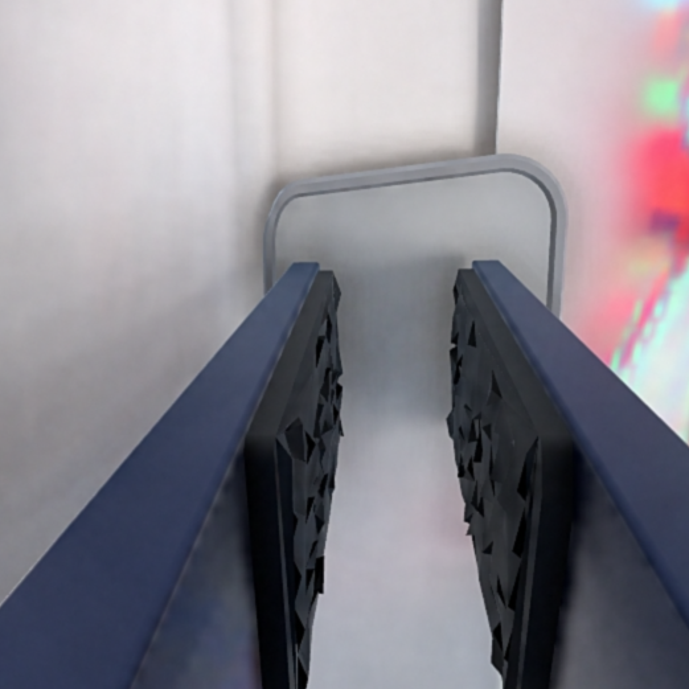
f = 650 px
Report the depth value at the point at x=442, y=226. The point at x=442, y=226 sits about 3.6 in away.
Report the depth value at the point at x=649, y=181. The point at x=649, y=181 sits about 3.6 in away.
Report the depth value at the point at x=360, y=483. The point at x=360, y=483 sits about 4.2 in away.
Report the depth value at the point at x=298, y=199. The point at x=298, y=199 sits about 3.6 in away.
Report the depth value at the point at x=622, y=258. The point at x=622, y=258 sits about 3.8 in away.
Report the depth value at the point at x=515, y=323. The point at x=515, y=323 sits about 2.4 in away.
